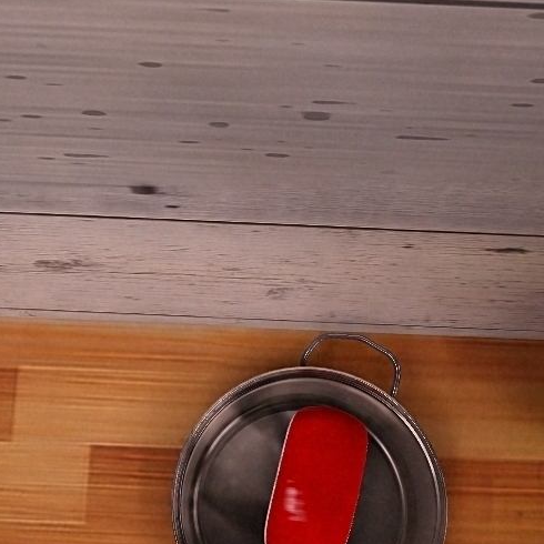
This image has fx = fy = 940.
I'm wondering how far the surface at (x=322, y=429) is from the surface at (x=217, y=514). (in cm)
5.5
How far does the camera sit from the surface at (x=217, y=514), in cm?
36.2
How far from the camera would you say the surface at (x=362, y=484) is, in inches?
14.6
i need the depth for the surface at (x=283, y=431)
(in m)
0.374
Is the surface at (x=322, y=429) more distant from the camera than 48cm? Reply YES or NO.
NO
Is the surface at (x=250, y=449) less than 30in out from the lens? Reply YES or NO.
YES
